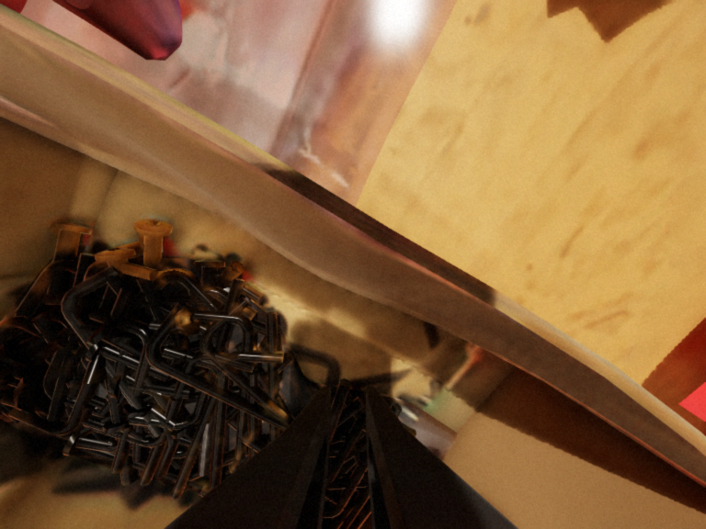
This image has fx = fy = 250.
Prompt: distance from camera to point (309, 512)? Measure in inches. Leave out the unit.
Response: 2.6

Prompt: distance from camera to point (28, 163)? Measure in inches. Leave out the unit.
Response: 3.1

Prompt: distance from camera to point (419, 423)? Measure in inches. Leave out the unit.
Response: 4.3

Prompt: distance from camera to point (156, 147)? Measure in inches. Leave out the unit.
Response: 1.7

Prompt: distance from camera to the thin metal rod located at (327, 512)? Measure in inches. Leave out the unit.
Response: 4.3

